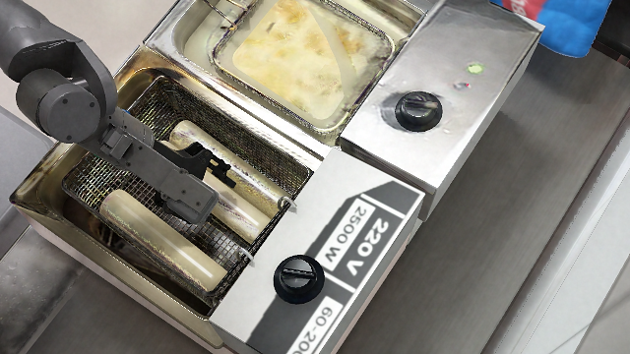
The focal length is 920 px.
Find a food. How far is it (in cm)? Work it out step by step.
Pixel: (269, 57)
Endpoints: (255, 27), (341, 83)
Apparent span = sqrt((341 - 255)**2 + (83 - 27)**2) = 103 px
Actual span ~ 14.4 cm
Depth = focal length * actual span / apparent span = 920 * 14.4 / 103 = 128.6 cm
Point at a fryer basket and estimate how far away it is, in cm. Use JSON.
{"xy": [229, 275], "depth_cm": 105.3}
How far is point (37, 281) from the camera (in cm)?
124.4
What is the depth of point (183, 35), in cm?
124.2
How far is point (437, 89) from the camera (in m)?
1.073
